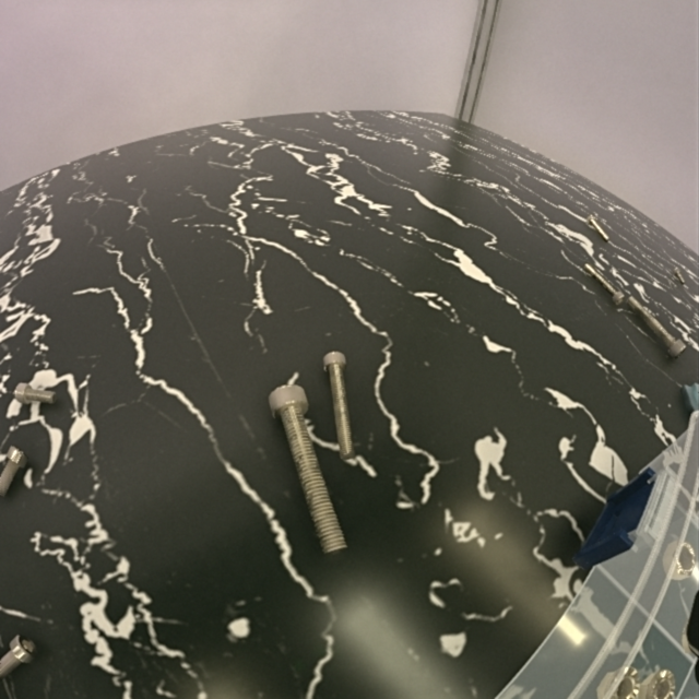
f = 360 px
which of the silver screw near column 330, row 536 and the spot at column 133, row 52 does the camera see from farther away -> spot at column 133, row 52
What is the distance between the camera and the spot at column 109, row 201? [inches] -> 7.6
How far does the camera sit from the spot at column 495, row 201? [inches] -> 9.5
